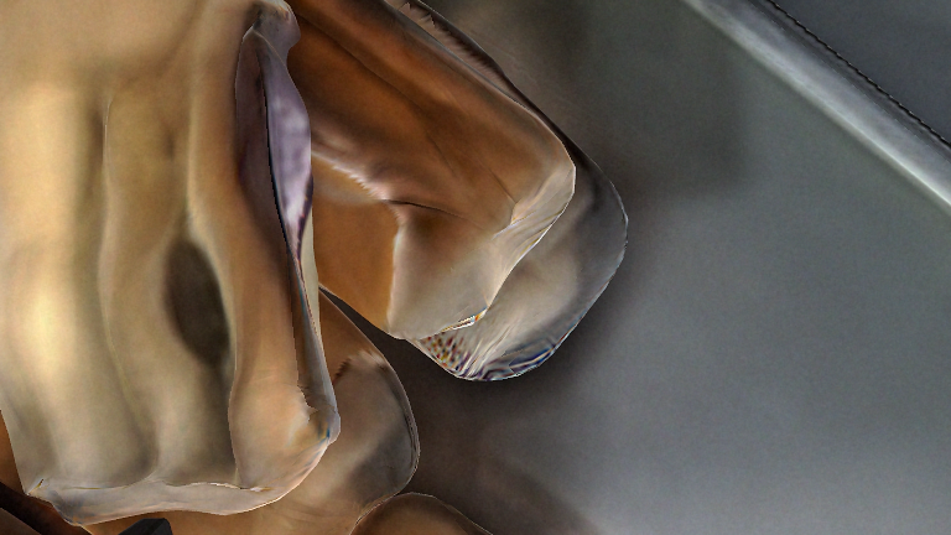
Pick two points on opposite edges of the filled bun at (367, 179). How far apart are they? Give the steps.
Actual size ≈ 5.1 cm
Edge pixels: (313, 252), (459, 58)
Size in the image = √((459 - 313)² + (252 - 58)²) = 243 px
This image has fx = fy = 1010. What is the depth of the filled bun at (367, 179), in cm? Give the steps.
Distance = focal length × actual size / size in the image = 1010 × 5.1 / 243 = 21.2 cm
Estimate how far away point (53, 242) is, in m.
0.175
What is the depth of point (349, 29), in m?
0.208
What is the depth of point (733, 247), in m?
0.282
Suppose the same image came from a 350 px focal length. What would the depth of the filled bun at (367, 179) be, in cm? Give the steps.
Distance = focal length × actual size / size in the image = 350 × 5.1 / 243 = 7.3 cm
